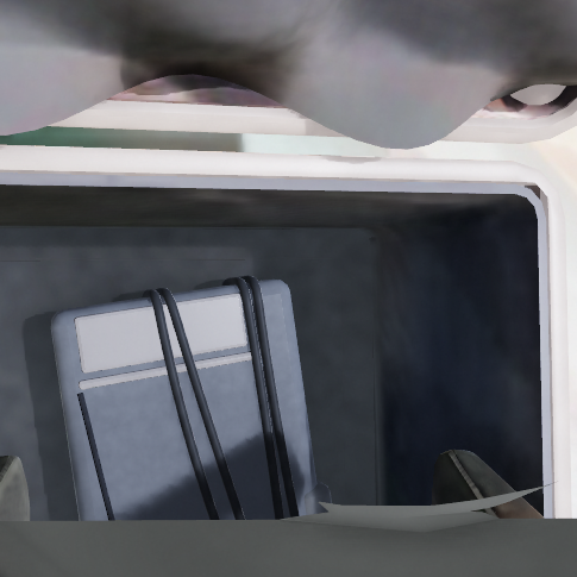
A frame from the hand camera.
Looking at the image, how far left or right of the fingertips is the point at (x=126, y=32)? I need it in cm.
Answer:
1.3 left
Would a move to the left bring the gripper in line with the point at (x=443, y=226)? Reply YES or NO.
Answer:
NO
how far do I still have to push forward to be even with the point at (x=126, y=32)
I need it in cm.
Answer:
0.6
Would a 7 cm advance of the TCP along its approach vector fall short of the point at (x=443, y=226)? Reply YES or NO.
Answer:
NO
